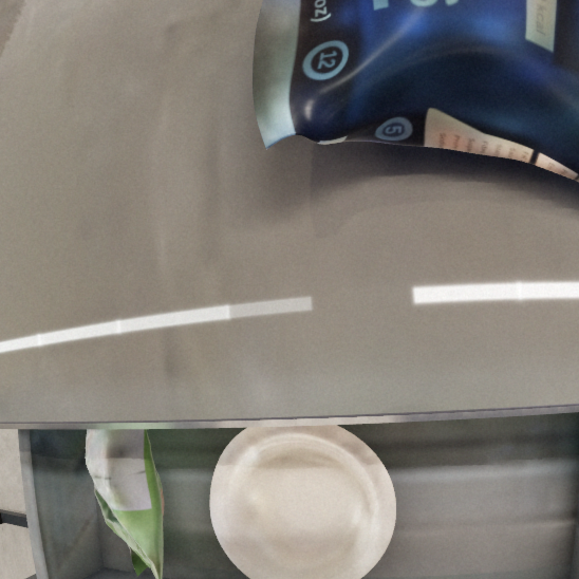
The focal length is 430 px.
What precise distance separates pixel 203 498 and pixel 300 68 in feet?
1.197

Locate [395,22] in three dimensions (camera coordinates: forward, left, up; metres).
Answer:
(0.104, -0.029, 0.078)

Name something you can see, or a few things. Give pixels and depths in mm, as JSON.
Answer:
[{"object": "blue chip bag", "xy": [558, 51], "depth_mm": 96}, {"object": "white bowl", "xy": [292, 523], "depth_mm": 334}, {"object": "green white chip bag", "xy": [136, 481], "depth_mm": 299}]

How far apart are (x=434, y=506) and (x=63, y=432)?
36.0cm

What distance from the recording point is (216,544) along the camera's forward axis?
1.137ft

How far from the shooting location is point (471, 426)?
1.056ft

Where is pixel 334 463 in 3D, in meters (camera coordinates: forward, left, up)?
(0.337, -0.039, -0.145)

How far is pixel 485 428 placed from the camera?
31.8cm

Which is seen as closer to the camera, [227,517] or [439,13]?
[439,13]

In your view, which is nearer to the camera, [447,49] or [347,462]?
[447,49]

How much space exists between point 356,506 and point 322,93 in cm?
31.7

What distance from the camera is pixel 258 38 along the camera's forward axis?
0.124 m

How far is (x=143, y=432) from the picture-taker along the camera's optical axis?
0.309 meters

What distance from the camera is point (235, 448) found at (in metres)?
0.320

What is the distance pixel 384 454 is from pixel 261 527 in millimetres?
125

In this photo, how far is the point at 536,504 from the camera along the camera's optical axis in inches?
11.42

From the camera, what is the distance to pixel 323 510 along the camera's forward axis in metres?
0.331

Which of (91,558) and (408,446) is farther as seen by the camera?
(91,558)
